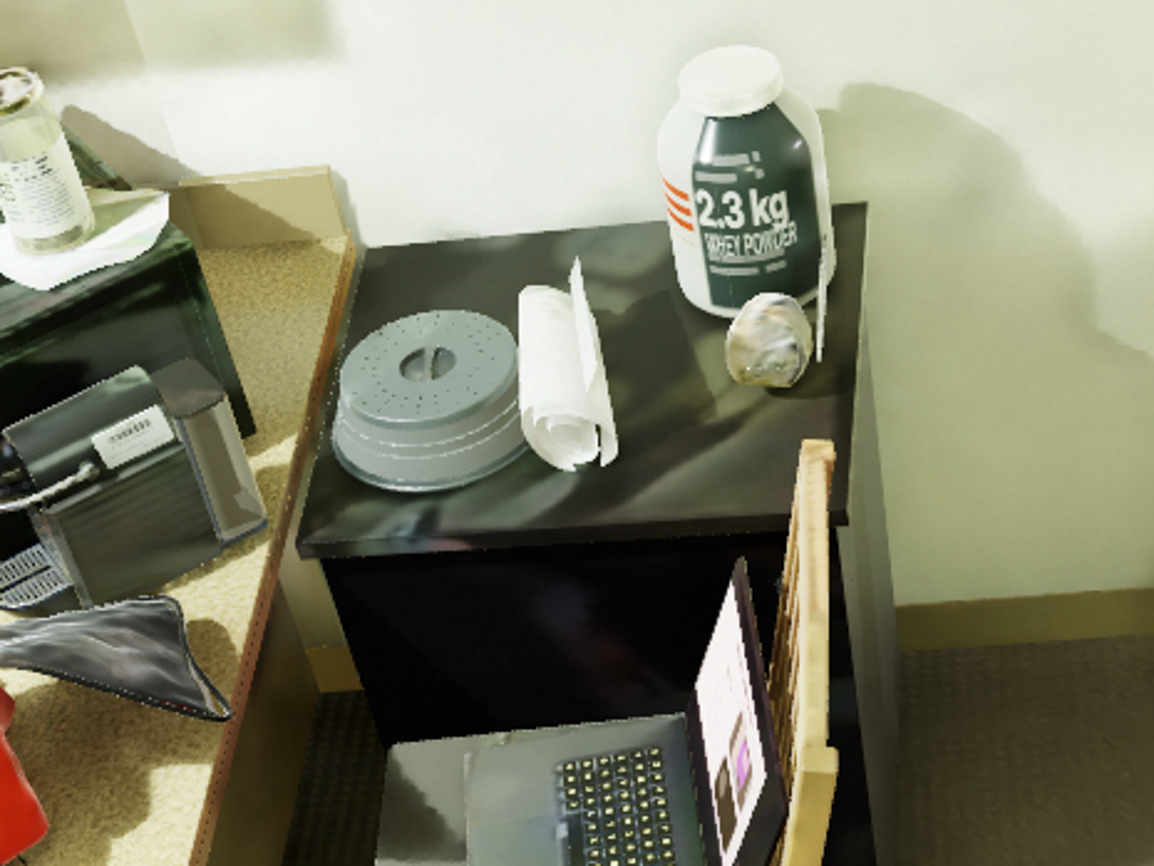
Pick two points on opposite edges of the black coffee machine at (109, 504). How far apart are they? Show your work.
Actual size ≈ 23.6 cm
Edge pixels: (60, 402), (151, 590)
Apparent size = √((151 − 60)² + (590 − 402)²) = 209 px
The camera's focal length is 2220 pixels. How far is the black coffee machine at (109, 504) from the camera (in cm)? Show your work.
Distance = focal length × actual size ÷ apparent size = 2220 × 23.6 ÷ 209 = 250.7 cm
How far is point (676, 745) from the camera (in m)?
2.42
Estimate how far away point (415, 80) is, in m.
2.79
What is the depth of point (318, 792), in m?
3.40
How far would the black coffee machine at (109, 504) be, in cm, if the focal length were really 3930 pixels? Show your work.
Distance = focal length × actual size ÷ apparent size = 3930 × 23.6 ÷ 209 = 443.8 cm
